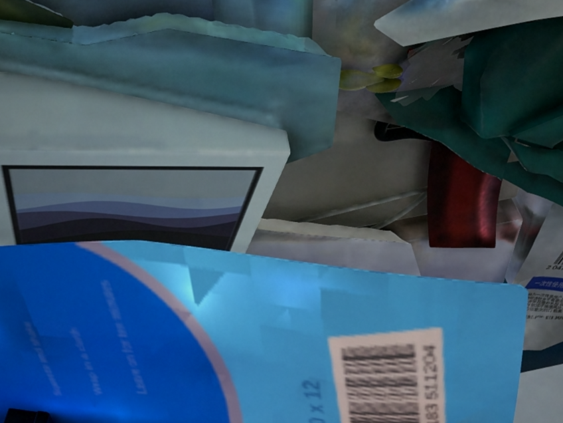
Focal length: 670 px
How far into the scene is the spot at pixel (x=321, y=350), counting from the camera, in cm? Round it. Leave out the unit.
9
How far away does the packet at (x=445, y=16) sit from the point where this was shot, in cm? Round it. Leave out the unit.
21
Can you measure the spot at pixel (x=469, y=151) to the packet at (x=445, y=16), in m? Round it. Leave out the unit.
0.09
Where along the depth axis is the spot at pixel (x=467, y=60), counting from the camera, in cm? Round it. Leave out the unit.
25
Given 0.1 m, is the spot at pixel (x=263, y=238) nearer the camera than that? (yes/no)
No.
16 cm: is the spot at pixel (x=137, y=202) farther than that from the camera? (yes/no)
Yes.
